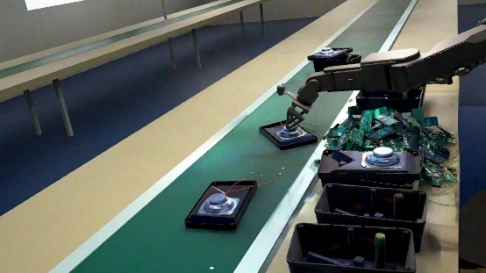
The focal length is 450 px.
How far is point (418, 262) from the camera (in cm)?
94.7
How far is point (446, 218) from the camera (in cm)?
107.9
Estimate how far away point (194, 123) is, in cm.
200.5
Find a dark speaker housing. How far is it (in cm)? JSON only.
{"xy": [298, 132], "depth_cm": 163.4}
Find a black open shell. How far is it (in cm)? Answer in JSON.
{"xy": [375, 262], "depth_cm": 92.6}
